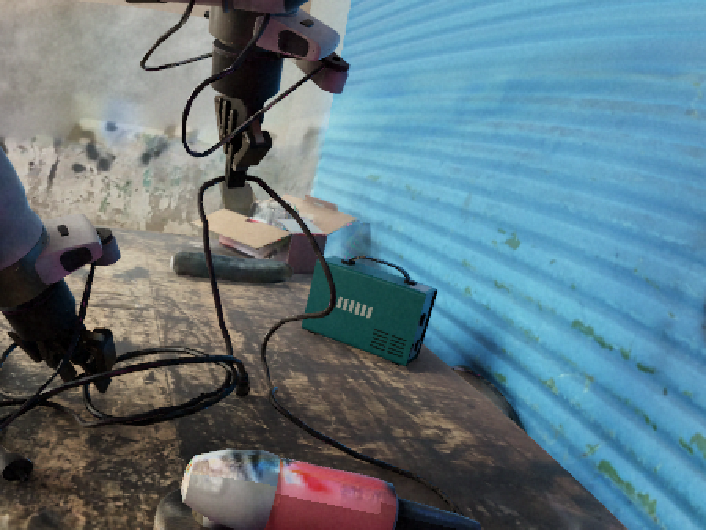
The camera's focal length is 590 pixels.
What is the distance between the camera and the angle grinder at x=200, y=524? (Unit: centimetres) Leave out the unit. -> 44.1
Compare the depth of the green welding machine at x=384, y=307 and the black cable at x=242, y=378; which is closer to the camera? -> black cable
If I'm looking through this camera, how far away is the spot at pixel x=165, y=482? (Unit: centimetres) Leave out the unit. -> 53.0
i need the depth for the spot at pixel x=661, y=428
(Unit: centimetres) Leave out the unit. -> 77.0
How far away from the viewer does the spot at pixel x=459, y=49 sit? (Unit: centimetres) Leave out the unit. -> 151.4
